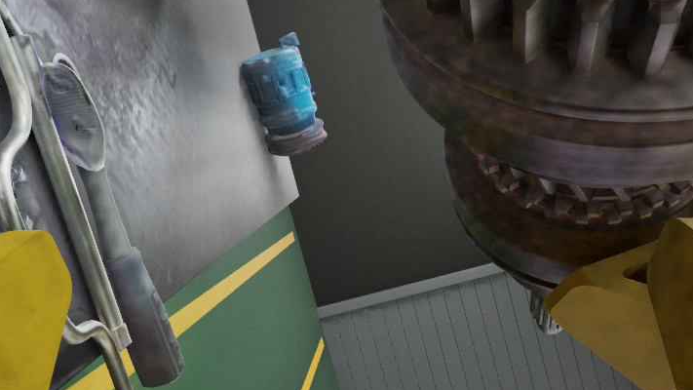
Is the spot at (175, 59) located more distant from the camera compared to the ratchet at (81, 148)?
(1) Yes (2) No
Answer: 1
The long chrome extension bar at (96, 274) is how far from the camera?
(1) 62.1 centimeters (2) 43.4 centimeters (3) 88.8 centimeters (4) 30.3 centimeters
Answer: 2
Give the depth of the spot at (138, 363) relative to the camera.
(1) 47.4 centimeters (2) 84.7 centimeters (3) 151.4 centimeters (4) 26.6 centimeters
Answer: 1
